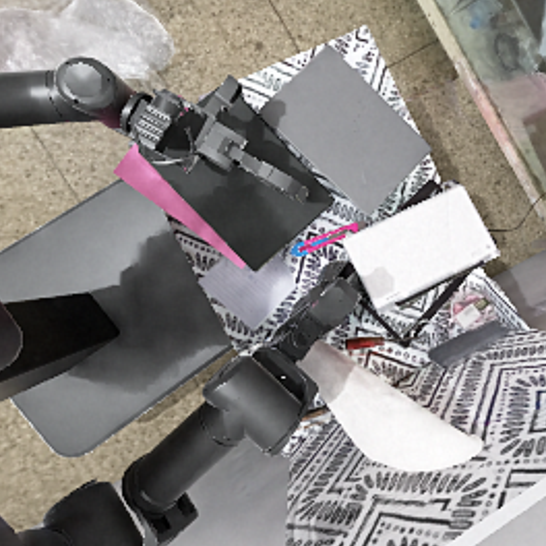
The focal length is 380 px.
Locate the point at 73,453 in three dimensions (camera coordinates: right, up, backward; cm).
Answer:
(-47.6, -46.8, -122.1)

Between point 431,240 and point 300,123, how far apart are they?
383 millimetres

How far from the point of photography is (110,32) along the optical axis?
1.397 meters

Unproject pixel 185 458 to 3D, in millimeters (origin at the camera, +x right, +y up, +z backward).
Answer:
(-90, -231, -546)

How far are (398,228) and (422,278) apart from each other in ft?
0.409

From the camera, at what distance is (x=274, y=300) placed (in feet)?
2.900

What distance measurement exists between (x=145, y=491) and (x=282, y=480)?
1.315ft

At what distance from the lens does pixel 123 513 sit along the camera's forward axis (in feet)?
1.923

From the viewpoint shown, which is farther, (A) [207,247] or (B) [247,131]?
(A) [207,247]

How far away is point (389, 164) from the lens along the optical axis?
778mm

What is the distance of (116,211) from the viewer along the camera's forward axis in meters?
1.188

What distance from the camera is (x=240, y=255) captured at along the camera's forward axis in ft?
2.633

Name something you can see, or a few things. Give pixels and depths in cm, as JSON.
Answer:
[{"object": "grey closed laptop", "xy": [377, 149], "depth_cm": 78.0}, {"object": "grey pouch", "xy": [447, 354], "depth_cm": 73.9}, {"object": "pink sheet", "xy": [135, 174], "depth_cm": 83.4}, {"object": "white rectangular slab", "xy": [398, 263], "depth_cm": 78.2}]

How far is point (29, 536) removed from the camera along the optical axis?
19.06 inches

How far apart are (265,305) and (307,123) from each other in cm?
41.1

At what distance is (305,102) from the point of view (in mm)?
794

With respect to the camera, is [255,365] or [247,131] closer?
[255,365]
